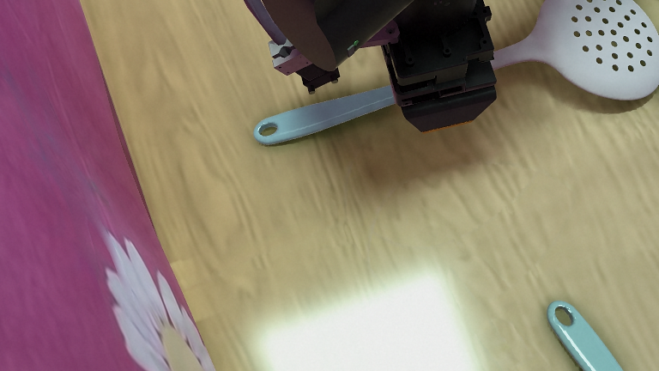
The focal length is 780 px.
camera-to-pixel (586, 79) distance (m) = 0.57
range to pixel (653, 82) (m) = 0.59
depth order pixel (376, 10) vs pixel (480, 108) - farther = pixel (480, 108)
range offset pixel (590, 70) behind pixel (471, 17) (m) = 0.10
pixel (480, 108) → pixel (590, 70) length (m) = 0.12
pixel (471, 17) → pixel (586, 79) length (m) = 0.15
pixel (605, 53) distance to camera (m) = 0.58
